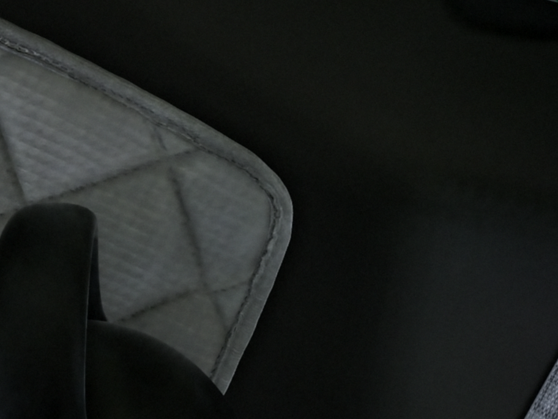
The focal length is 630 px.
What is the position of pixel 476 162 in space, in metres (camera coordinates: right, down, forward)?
(0.091, -0.022, 0.293)

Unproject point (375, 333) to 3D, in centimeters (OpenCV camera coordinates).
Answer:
(4.4, 5.6, 28.8)

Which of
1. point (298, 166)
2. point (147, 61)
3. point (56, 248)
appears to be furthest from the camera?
point (298, 166)

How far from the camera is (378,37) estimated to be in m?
0.265

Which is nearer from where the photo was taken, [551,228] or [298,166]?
[298,166]

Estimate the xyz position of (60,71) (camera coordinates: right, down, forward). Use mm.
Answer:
(-79, -50, 220)

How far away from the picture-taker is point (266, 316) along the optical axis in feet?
0.877

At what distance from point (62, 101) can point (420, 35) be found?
6.03 inches

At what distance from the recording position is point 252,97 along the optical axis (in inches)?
9.83

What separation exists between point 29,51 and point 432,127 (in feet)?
0.562

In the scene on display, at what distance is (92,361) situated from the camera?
14.2cm

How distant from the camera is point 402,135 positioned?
27.7 cm

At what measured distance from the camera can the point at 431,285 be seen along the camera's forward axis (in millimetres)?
295

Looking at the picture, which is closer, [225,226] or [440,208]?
[225,226]

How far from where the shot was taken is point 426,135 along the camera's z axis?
0.281 m

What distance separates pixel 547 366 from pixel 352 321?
11.6cm

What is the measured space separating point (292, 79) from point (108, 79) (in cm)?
7.4

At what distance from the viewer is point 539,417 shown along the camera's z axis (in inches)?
12.93

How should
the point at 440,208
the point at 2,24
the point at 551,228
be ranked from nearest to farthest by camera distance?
the point at 2,24 → the point at 440,208 → the point at 551,228

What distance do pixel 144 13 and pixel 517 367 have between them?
24.4 centimetres

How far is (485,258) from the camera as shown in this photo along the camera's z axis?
0.304m

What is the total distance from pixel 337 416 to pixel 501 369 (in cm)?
8.9

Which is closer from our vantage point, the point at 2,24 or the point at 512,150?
the point at 2,24
